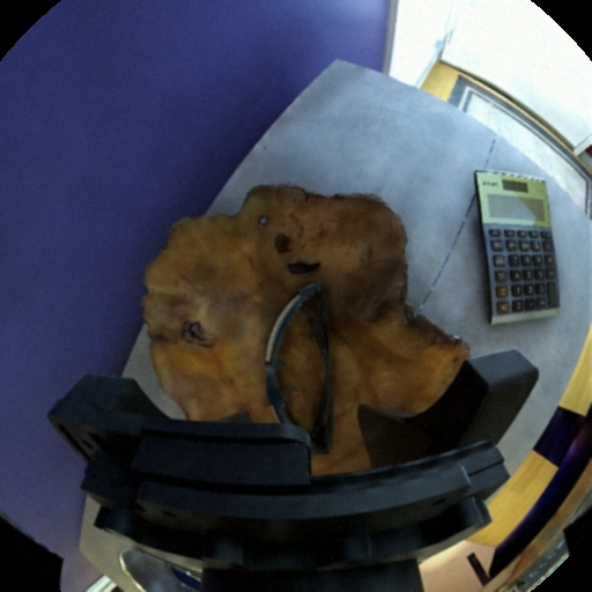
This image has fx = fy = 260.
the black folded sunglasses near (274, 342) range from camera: 17 centimeters
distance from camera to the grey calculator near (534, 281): 17 centimeters
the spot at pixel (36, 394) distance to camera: 15 centimeters
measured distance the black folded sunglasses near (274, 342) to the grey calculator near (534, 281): 25 centimeters
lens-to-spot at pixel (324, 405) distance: 19 centimeters
